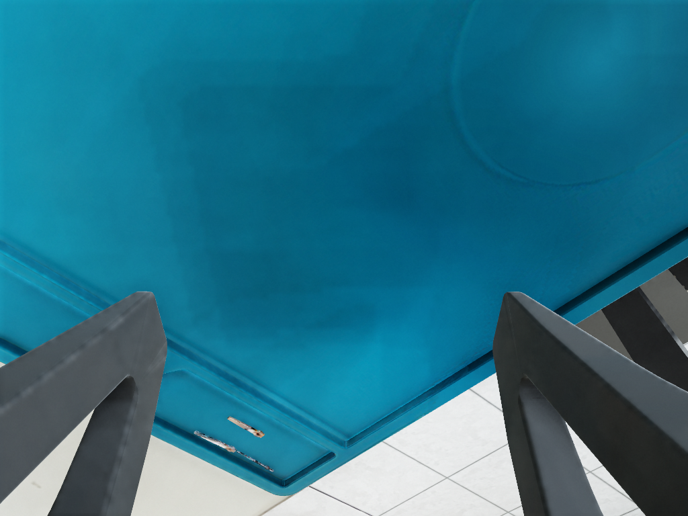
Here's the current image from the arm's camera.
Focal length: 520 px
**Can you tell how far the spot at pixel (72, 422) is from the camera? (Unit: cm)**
Around 6.6 centimeters.

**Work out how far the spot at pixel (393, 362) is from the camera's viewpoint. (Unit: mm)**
About 139 millimeters from the camera.

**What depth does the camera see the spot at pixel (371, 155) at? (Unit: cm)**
10.4 centimeters.

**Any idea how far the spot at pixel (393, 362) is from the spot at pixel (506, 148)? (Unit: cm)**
Estimated: 6.4 centimeters.

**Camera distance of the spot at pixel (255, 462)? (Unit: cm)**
Approximately 16.3 centimeters.

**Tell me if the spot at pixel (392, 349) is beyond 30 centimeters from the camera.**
No.

